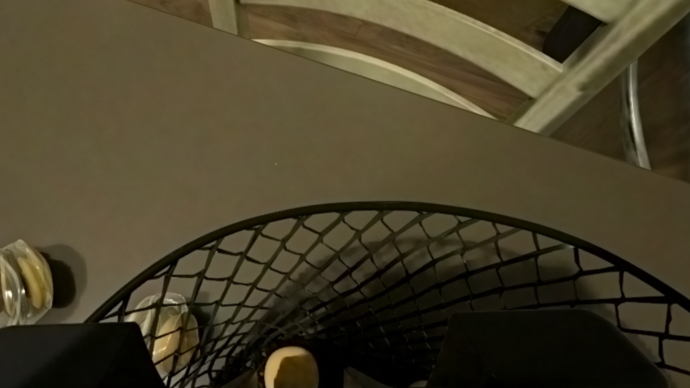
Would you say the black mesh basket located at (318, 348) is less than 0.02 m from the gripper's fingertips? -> No.
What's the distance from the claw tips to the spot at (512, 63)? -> 0.403 m.
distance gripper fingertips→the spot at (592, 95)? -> 0.399 m.
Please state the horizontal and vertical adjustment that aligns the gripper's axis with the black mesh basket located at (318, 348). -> 0.009 m right, 0.020 m down.
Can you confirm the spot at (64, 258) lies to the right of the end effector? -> No.
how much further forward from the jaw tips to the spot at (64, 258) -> 0.067 m.
